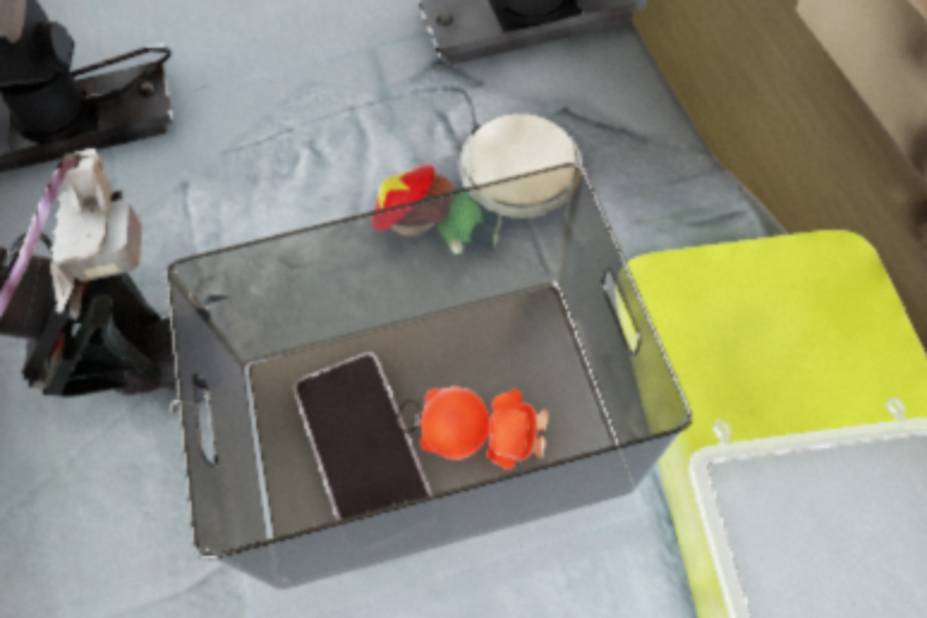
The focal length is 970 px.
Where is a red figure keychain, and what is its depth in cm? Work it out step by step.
Position in the image: (451, 425)
Opposite edges: (470, 454), (473, 393)
Span in pixels = √((473 − 470)² + (454 − 393)²) = 61 px
Actual span ≈ 4.2 cm
Depth = focal length × actual span ÷ span in pixels = 970 × 4.2 ÷ 61 = 66.8 cm
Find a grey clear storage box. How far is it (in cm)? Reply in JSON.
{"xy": [532, 238], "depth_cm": 72.4}
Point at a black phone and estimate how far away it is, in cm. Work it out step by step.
Position in the image: (346, 432)
Opposite edges: (314, 451), (404, 421)
Span in pixels = √((404 − 314)² + (451 − 421)²) = 95 px
Actual span ≈ 6.8 cm
Depth = focal length × actual span ÷ span in pixels = 970 × 6.8 ÷ 95 = 69.4 cm
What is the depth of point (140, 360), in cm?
68.2
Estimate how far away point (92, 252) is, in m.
0.582
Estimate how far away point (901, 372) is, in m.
0.688
